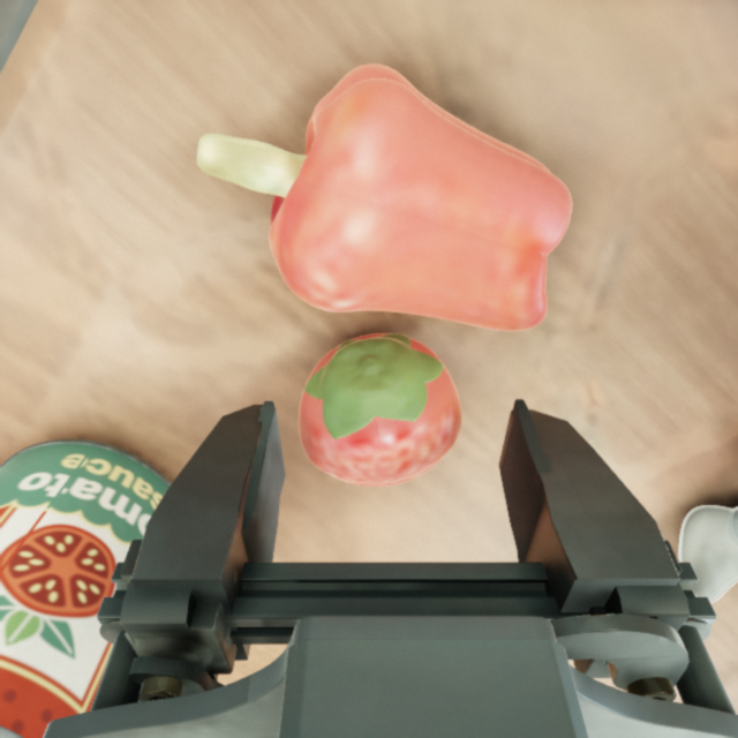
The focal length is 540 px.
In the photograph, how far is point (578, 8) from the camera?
0.388 feet

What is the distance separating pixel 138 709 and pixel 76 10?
0.134 meters

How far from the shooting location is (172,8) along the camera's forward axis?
0.117 metres

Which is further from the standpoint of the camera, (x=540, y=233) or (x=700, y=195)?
(x=700, y=195)

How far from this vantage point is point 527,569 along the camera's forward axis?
0.308 ft

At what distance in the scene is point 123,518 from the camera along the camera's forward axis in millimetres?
149

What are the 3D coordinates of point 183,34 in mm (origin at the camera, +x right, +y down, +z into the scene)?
(-40, -73, 119)

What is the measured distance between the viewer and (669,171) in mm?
134

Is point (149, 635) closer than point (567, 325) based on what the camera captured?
Yes

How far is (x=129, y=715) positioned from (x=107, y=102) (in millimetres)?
122

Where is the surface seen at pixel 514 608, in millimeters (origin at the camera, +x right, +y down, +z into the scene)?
(24, 39, 88)

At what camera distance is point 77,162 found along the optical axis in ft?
0.427

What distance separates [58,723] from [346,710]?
0.051 metres

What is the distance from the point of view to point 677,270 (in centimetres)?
14.5

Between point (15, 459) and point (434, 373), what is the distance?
127 mm

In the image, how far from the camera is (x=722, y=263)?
0.144 m

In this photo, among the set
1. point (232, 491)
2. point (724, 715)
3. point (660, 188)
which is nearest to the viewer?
point (724, 715)
